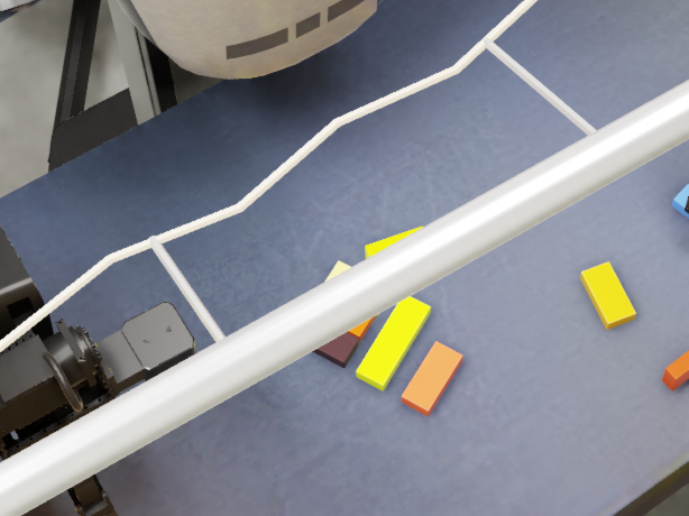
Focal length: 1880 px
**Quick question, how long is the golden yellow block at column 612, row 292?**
0.06 metres

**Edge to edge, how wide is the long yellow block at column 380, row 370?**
0.03 metres

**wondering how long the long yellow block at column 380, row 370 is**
0.09 metres

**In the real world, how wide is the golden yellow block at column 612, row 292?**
0.03 metres

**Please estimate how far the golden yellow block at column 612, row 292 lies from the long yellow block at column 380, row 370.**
0.23 metres

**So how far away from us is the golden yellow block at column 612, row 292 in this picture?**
1.72 metres

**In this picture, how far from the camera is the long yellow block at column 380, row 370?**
1.70 metres

